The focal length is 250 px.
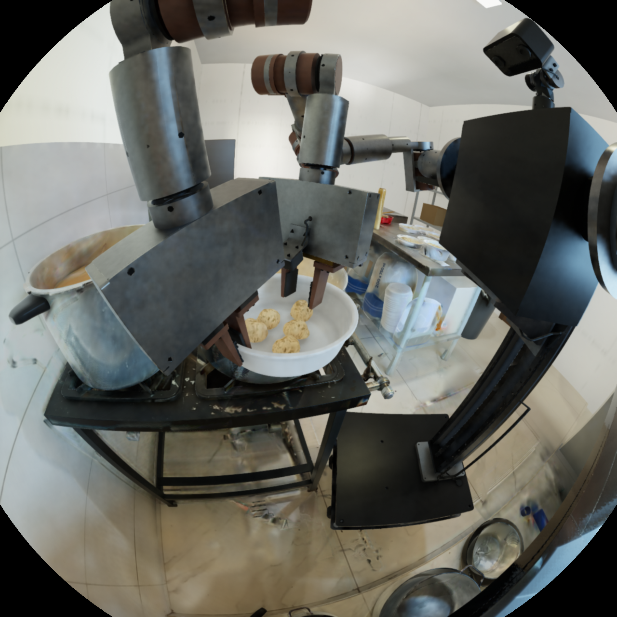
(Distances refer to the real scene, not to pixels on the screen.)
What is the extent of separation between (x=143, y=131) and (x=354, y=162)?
1.820 feet

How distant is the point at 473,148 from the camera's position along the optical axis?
320mm

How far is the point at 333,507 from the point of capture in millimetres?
685

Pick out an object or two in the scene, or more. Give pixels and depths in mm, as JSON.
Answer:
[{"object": "black gas stove", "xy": [191, 418], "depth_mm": 415}, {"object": "black metal stove", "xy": [328, 379], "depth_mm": 531}]

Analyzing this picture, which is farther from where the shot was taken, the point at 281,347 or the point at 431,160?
the point at 431,160

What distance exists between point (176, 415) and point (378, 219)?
1693 millimetres

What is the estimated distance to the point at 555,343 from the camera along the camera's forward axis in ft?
1.12

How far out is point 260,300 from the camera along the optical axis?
37.3 cm

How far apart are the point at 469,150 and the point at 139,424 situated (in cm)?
82.5

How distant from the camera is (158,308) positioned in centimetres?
13.0

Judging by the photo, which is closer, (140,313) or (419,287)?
(140,313)

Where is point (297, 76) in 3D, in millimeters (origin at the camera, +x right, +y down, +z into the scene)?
(-12, -249, 189)

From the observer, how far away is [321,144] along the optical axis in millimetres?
225

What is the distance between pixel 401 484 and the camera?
27.06 inches

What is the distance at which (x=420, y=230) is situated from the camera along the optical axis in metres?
1.78

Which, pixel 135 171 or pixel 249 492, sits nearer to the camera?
pixel 135 171

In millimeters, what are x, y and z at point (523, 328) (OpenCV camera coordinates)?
(392, 36, 341)

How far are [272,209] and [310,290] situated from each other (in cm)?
14.5
